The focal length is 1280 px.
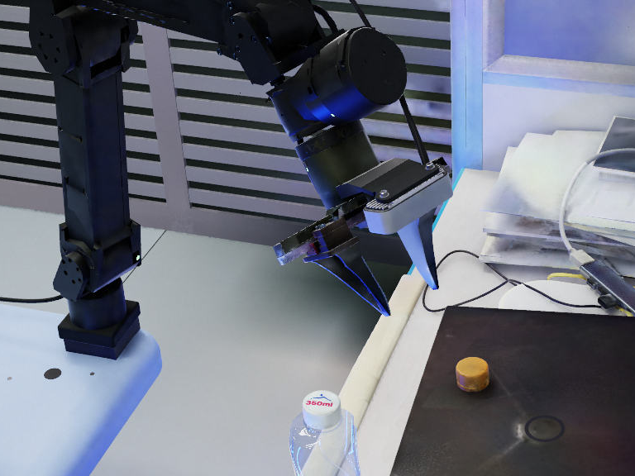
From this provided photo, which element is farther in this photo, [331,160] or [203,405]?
[203,405]

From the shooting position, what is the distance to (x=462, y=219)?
1.614 metres

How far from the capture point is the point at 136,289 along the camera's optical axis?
9.315 ft

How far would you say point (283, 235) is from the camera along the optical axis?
9.569 ft

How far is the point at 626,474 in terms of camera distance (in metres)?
1.082

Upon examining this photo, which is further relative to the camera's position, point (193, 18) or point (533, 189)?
point (533, 189)

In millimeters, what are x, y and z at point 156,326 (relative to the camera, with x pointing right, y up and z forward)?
(-341, -187, 2722)

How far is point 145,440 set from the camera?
2.421m

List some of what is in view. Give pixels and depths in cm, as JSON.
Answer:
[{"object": "dark usb hub", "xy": [606, 285], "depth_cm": 134.3}]

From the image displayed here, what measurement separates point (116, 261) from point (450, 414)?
39.2 centimetres

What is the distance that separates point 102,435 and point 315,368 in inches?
49.67

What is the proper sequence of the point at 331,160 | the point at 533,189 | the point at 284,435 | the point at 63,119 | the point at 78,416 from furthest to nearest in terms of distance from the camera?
1. the point at 284,435
2. the point at 533,189
3. the point at 78,416
4. the point at 63,119
5. the point at 331,160

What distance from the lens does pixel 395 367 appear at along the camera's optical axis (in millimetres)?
1377

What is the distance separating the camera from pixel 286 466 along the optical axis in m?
2.338

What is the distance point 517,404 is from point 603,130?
561 millimetres

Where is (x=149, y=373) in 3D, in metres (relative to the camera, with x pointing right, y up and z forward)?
(-0.185, -0.149, 1.413)

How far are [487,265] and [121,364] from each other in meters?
0.449

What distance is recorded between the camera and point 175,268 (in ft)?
9.505
